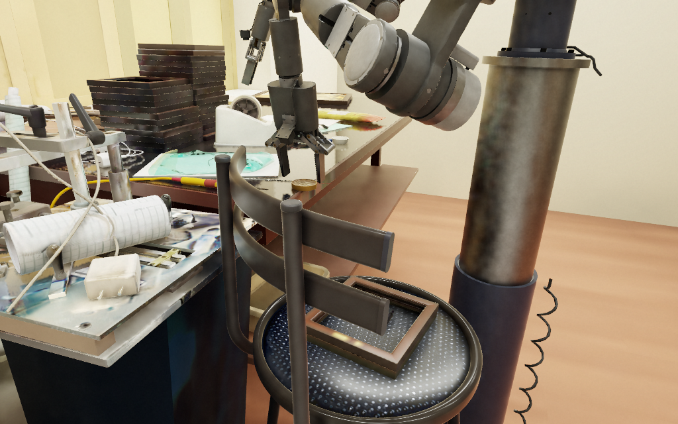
1. In the actual world, the cream charger near column 125, row 270 is how far from the black chair near column 312, row 377?
About 29.3cm, straight-line.
2. What depth would a depth sensor at the camera report for the black chair near column 312, row 377?
I'd say 60.0cm.
3. Distance of the cream charger near column 125, row 270 from the lens?
Maybe 50.8cm.
4. distance camera point column 257, row 96
Estimated at 221.3cm.
